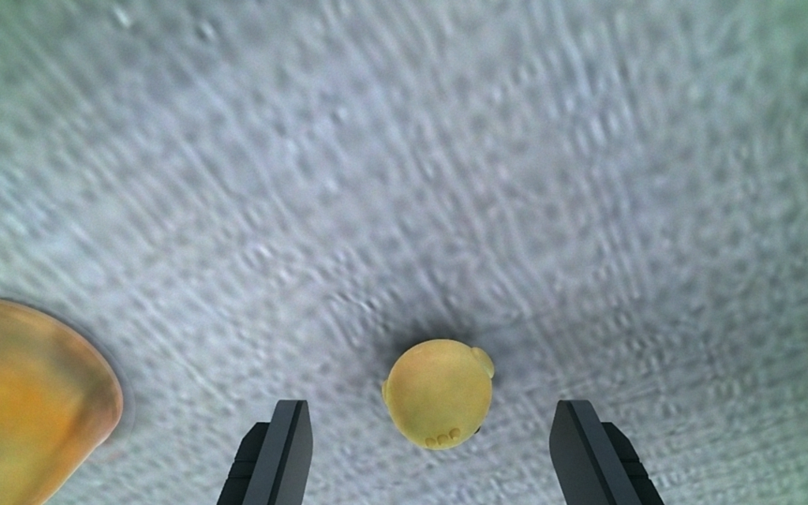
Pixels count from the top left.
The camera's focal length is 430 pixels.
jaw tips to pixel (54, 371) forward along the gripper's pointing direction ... 23 mm
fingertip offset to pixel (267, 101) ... 45 mm left, 77 mm up, 41 mm forward
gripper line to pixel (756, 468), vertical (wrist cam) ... 71 mm down
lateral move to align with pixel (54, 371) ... 122 mm left
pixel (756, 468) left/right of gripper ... right
